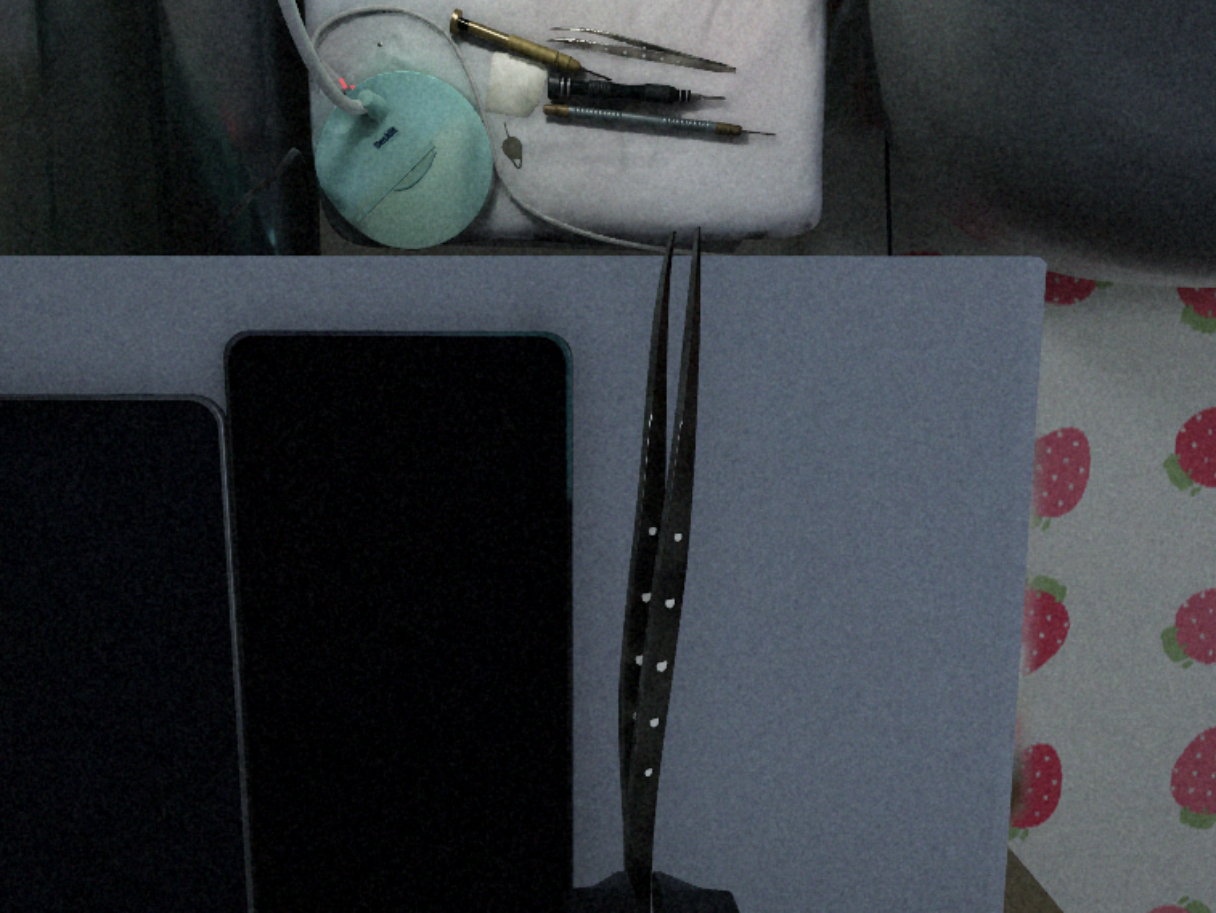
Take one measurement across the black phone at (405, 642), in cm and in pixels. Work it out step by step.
Physical size: about 8.3 cm
Endpoints: (239, 642), (573, 642)
Size in pixels = 573 - 239 = 334 px
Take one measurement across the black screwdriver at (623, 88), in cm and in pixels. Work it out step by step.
Physical size: about 9.9 cm
Endpoints: (548, 85), (690, 92)
Size in pixels = sqrt((690 - 548)^2 + (92 - 85)^2) = 142 px
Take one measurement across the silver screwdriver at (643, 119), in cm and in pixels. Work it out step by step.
Physical size: about 16.4 cm
Endpoints: (543, 108), (775, 134)
Size in pixels = sqrt((775 - 543)^2 + (134 - 108)^2) = 233 px
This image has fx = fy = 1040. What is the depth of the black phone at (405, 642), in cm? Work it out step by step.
Depth = focal length * physical size / size in pixels = 1040 * 8.3 / 334 = 25.8 cm
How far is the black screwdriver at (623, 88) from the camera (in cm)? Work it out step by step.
Depth = focal length * physical size / size in pixels = 1040 * 9.9 / 142 = 72.5 cm
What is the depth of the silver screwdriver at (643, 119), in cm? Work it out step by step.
Depth = focal length * physical size / size in pixels = 1040 * 16.4 / 233 = 73.2 cm
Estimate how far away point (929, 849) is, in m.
0.274
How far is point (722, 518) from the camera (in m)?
0.261
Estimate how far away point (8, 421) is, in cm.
25.1
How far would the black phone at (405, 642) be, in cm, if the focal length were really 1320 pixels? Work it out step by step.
Depth = focal length * physical size / size in pixels = 1320 * 8.3 / 334 = 32.8 cm
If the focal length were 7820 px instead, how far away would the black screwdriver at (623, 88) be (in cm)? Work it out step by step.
Depth = focal length * physical size / size in pixels = 7820 * 9.9 / 142 = 545.2 cm
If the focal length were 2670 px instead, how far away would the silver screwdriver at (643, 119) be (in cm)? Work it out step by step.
Depth = focal length * physical size / size in pixels = 2670 * 16.4 / 233 = 187.9 cm
